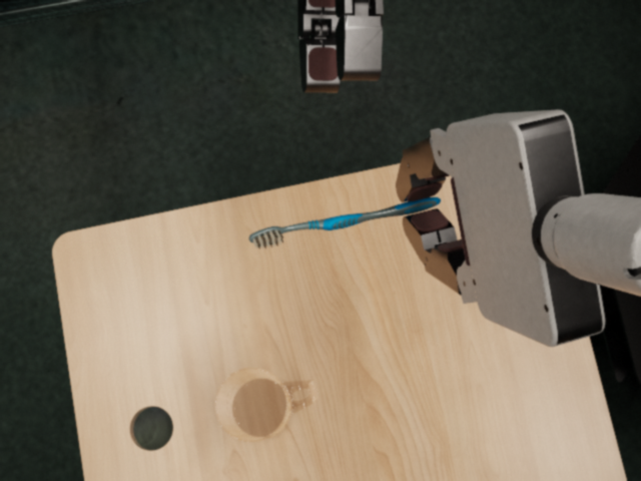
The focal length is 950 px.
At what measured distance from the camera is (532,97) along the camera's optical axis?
5.997ft

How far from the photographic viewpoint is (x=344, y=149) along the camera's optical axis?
1824mm

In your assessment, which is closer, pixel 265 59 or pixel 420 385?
pixel 420 385

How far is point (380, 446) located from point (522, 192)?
0.53m

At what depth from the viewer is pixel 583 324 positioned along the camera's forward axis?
24.92 inches

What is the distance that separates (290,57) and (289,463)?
100.0 cm

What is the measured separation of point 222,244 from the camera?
3.723 feet

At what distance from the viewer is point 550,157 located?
0.61m

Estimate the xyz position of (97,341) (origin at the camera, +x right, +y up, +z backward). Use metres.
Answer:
(-0.261, -0.118, -1.118)

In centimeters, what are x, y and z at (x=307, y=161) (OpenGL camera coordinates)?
(-2.4, 15.0, -182.2)

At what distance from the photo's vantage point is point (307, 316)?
3.648ft

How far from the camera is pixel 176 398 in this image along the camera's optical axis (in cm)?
110.0

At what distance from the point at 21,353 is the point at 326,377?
2.879 ft

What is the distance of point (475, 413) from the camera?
42.53 inches

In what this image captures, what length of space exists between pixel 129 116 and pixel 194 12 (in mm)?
248

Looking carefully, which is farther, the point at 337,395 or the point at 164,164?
the point at 164,164

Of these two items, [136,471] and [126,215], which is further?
[126,215]
